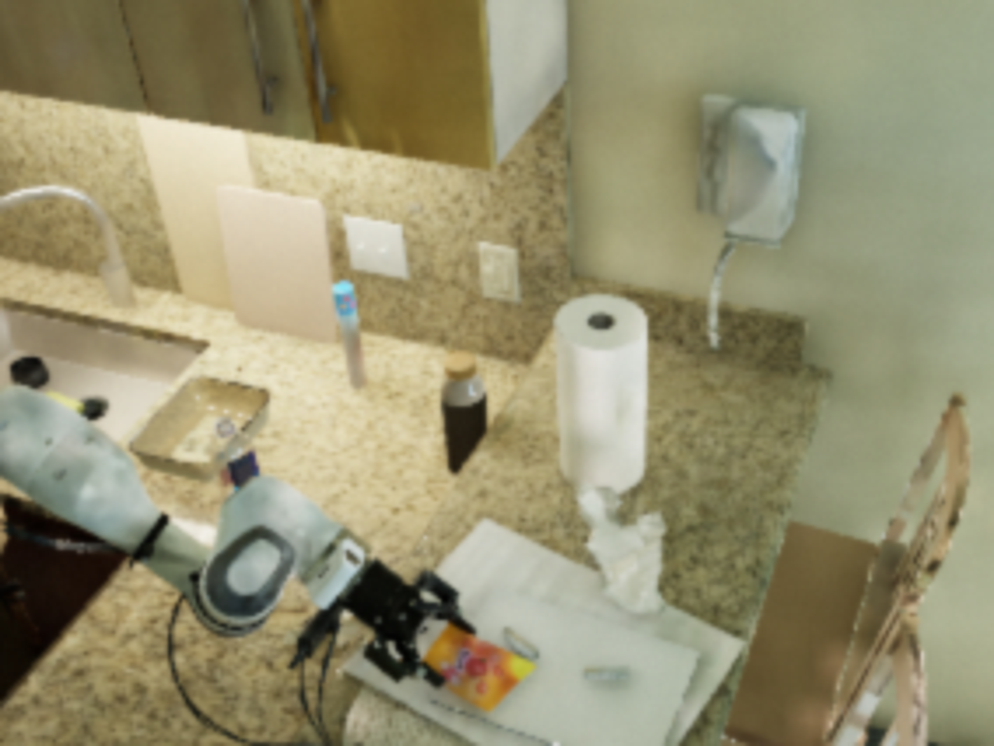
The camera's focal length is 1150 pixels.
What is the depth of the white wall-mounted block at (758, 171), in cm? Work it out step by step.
Actual size ≈ 20.5 cm
Endpoints: (751, 237), (765, 109)
Apparent size = √((765 - 751)² + (237 - 109)²) = 129 px
Distance from the camera = focal length · actual size / apparent size = 1150 · 20.5 / 129 = 182.8 cm
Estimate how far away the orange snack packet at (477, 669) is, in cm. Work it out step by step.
Actual size ≈ 11.8 cm
Endpoints: (431, 647), (514, 688)
Apparent size = √((514 - 431)² + (688 - 647)²) = 93 px
Distance from the camera = focal length · actual size / apparent size = 1150 · 11.8 / 93 = 145.9 cm
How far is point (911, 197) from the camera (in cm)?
175.0
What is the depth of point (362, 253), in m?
2.120
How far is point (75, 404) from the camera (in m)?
2.284
